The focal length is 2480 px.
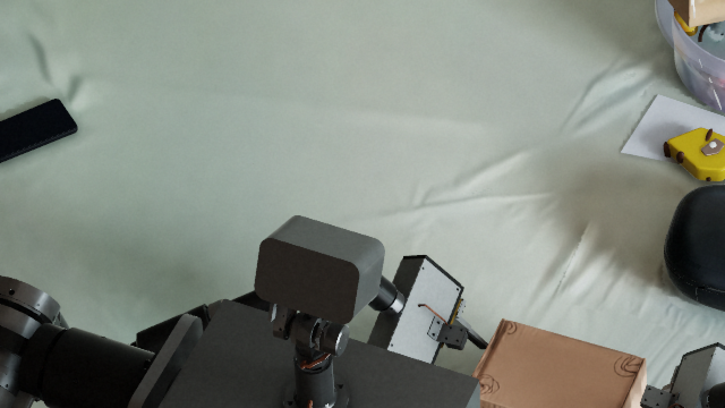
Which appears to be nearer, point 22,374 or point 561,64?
point 22,374

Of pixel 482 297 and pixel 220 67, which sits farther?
pixel 220 67

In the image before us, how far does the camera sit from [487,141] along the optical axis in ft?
12.060

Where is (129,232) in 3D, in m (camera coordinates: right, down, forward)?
(-0.336, 0.042, 3.579)

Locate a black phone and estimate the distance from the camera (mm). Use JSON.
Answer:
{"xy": [39, 128], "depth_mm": 3712}

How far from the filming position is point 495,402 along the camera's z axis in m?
3.217

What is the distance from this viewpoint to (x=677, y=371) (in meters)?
3.176

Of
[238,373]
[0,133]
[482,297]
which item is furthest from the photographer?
[0,133]

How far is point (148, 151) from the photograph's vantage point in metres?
3.686

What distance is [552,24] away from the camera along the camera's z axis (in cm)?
383.8

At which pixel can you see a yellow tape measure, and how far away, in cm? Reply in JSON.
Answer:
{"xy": [706, 143], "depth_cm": 361.7}

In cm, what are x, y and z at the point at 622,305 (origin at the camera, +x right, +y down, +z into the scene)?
(36.2, 14.1, 345.6)

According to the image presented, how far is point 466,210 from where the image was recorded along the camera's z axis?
358.5 centimetres

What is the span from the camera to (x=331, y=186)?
3.626 meters

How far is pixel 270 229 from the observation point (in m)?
3.573

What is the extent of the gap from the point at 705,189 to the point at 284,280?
1156 mm

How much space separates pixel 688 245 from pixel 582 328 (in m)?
0.186

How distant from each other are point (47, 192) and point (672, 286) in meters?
0.921

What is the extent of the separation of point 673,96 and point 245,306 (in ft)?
4.061
